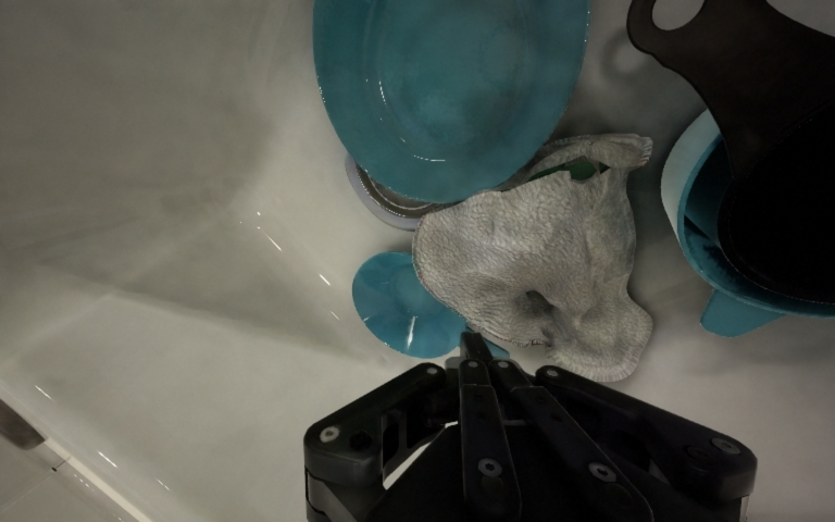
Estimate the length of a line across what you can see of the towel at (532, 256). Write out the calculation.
Physical span ≈ 13.2 cm
Edge pixels: (412, 256), (633, 257)
Span in the image = √((633 − 412)² + (257 − 256)²) = 221 px
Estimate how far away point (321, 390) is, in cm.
24.8
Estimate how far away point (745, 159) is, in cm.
9.2
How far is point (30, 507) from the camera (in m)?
0.200
